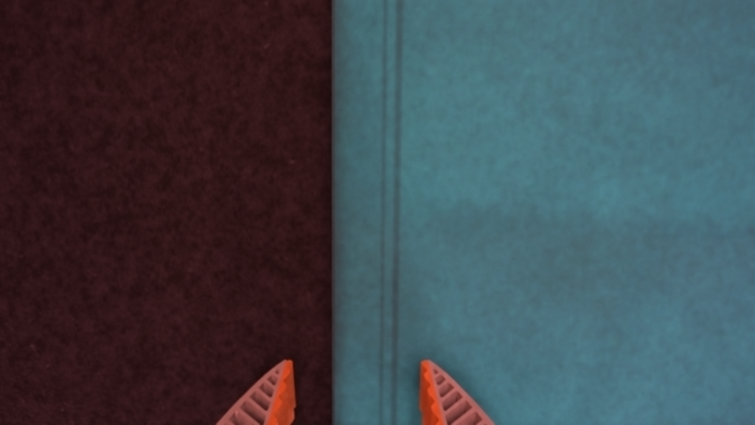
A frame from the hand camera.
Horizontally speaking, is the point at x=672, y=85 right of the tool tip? yep
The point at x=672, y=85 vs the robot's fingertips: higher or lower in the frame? higher
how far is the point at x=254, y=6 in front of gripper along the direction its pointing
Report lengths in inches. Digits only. 1.5
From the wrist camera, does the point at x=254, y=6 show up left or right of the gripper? left
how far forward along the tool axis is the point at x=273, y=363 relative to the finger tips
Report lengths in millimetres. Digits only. 16
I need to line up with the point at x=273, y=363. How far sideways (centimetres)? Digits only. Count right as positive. -2.7
